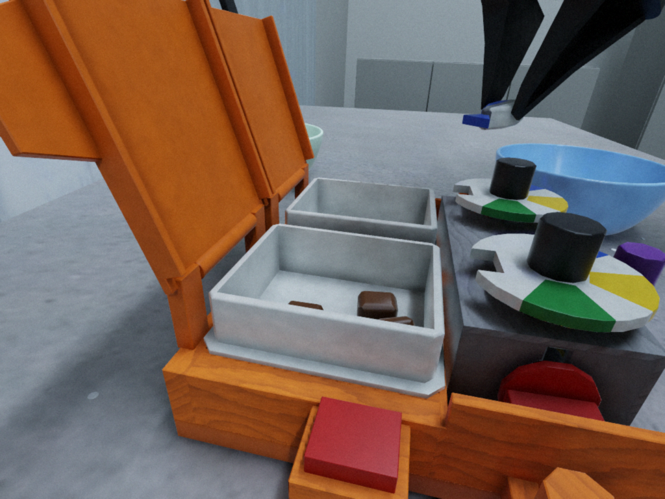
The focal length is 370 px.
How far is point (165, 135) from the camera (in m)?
0.116
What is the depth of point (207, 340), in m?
0.123
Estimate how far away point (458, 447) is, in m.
0.102
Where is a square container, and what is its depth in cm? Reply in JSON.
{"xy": [336, 264], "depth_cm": 16.6}
